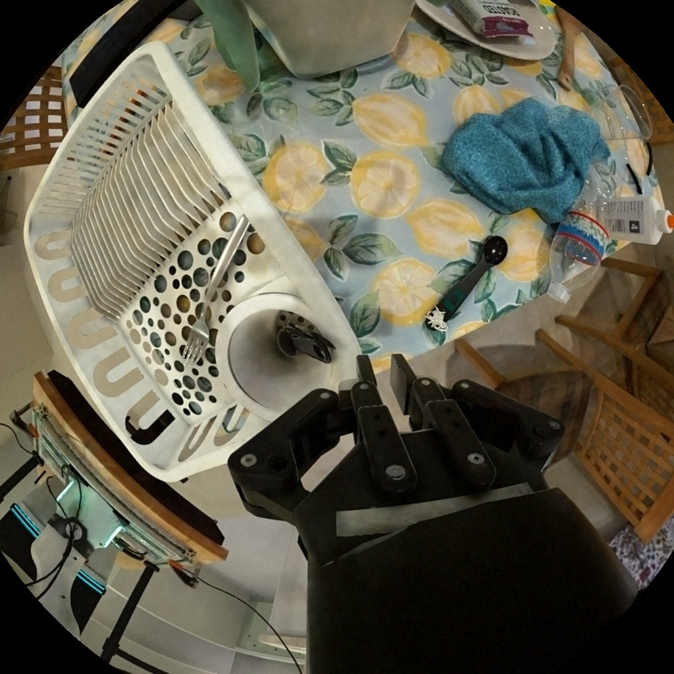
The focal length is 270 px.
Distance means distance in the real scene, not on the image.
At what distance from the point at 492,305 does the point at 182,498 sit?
708 millimetres

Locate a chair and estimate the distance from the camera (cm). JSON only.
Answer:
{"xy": [543, 393], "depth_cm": 64.3}

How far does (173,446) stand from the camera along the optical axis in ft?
1.098

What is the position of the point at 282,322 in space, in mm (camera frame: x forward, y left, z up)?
(317, 63, 17)

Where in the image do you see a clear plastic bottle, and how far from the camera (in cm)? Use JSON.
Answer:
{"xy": [574, 257], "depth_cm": 20.8}

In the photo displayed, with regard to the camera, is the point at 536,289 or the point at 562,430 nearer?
the point at 562,430

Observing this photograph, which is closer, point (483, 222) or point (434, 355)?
point (483, 222)

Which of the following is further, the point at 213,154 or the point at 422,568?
the point at 213,154

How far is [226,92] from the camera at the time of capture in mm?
227

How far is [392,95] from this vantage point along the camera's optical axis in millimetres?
221

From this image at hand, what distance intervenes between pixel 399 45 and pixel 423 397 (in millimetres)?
392

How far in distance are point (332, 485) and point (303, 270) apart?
15.4cm

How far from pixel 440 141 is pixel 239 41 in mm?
227

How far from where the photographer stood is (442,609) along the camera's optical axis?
0.071ft

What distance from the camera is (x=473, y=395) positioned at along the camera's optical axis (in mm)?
112

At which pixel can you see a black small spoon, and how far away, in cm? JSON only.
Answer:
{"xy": [459, 293], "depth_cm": 28.3}

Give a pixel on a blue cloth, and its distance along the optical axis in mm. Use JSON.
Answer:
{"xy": [481, 158], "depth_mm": 206}

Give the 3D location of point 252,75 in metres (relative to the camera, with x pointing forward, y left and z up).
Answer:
(0.148, 0.071, 0.220)

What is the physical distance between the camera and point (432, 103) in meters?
0.220

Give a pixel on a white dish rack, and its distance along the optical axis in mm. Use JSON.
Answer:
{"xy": [105, 247], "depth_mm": 273}

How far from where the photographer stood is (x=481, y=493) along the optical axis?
62 mm

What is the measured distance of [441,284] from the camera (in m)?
0.291
